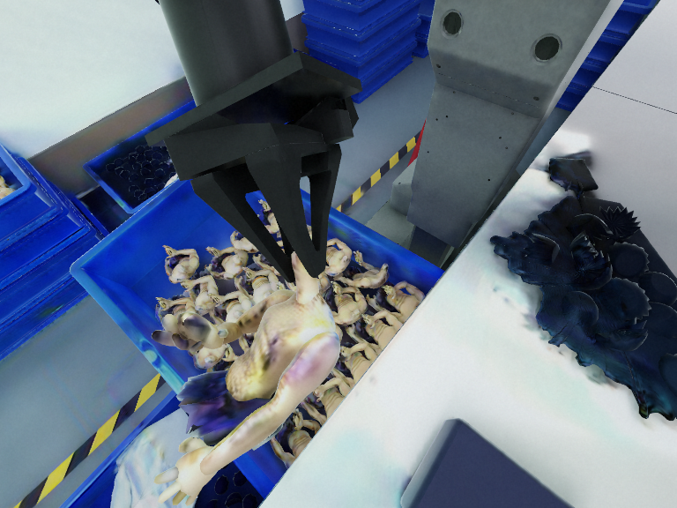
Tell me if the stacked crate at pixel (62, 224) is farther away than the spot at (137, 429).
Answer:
Yes
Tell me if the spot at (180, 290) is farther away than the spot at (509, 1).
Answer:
Yes
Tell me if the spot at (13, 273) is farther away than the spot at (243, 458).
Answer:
Yes
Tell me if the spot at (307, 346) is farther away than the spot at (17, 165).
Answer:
No
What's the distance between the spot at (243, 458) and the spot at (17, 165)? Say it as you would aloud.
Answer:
One thousand one hundred seventy-six millimetres
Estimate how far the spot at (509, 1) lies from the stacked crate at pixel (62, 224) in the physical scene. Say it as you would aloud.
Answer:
One thousand three hundred sixty-six millimetres
